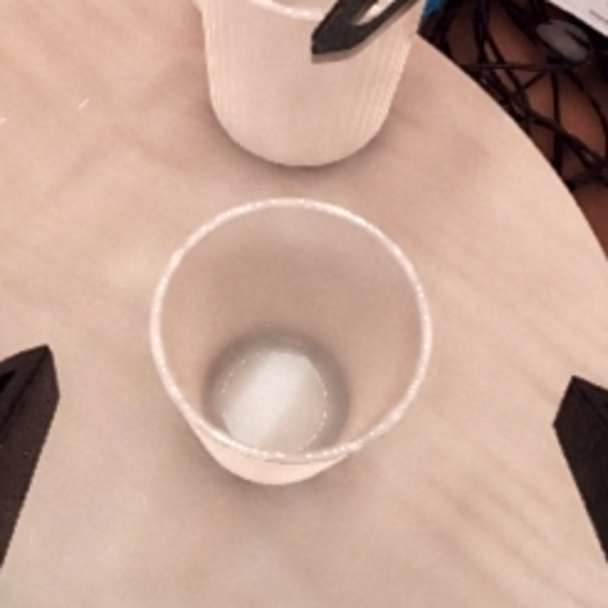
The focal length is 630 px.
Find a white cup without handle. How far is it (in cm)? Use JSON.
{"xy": [273, 367], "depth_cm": 25.7}
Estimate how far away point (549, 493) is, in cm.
24.8
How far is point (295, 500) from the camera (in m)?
0.244
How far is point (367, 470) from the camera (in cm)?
24.9
